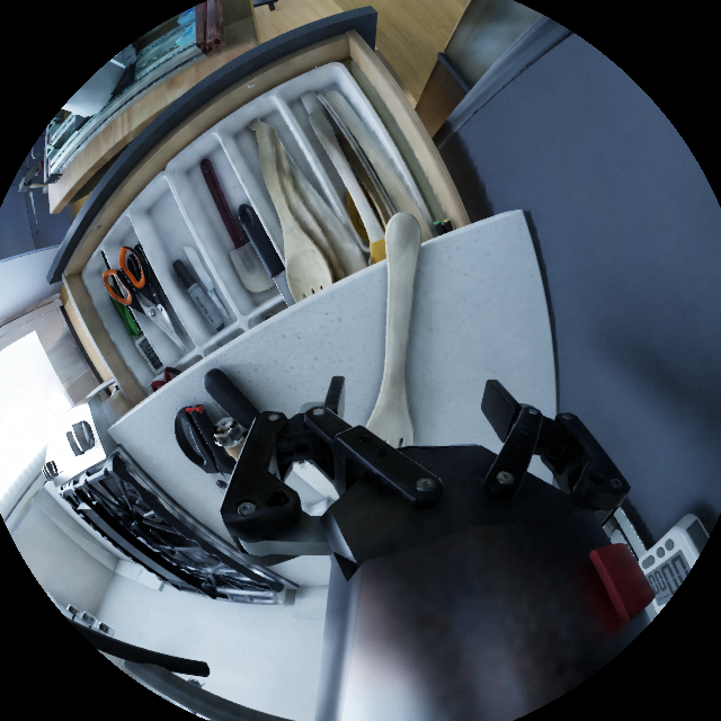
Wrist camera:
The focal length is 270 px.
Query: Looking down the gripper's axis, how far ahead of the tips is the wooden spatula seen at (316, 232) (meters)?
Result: 0.179 metres
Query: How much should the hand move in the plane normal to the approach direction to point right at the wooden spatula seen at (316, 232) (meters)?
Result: left: 0.093 metres, then up: 0.111 metres
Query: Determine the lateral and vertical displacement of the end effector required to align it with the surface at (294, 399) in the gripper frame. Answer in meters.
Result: left: 0.106 metres, then down: 0.064 metres
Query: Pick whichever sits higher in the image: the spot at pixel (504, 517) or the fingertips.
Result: the fingertips
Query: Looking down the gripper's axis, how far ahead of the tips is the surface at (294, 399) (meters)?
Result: 0.089 metres
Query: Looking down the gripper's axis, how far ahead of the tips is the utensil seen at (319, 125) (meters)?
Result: 0.194 metres
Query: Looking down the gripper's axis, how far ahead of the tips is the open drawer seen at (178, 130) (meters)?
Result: 0.131 metres
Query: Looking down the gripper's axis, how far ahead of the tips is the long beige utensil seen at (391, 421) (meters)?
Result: 0.081 metres
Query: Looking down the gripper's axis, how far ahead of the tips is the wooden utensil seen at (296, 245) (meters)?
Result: 0.178 metres
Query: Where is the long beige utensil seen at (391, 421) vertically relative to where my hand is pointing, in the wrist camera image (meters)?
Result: down: 0.085 metres
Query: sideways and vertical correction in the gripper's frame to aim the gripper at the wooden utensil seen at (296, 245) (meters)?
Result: left: 0.117 metres, then up: 0.096 metres
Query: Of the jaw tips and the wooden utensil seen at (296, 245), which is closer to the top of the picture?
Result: the wooden utensil seen at (296, 245)
